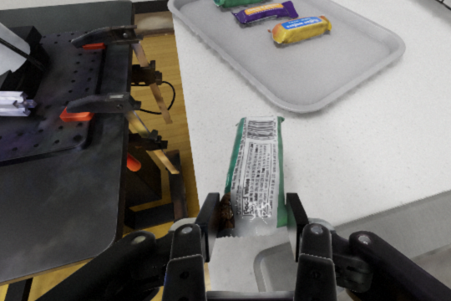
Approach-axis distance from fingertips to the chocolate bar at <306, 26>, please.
290 mm
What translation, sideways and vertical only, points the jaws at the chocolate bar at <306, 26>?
right by 94 mm, up by 193 mm
